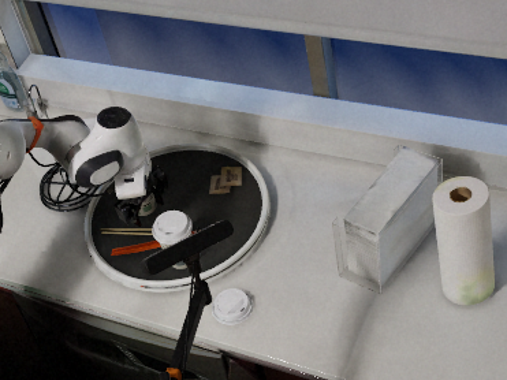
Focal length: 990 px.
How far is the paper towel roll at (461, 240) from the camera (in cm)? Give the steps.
Real size ≈ 10.2 cm
Opposite edges: (437, 243), (491, 237)
Size in the image = √((491 − 437)² + (243 − 237)²) = 54 px
Depth = focal length × real size / size in the image = 990 × 10.2 / 54 = 187.0 cm
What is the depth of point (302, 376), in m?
2.049
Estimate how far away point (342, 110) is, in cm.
239.3
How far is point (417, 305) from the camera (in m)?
2.066
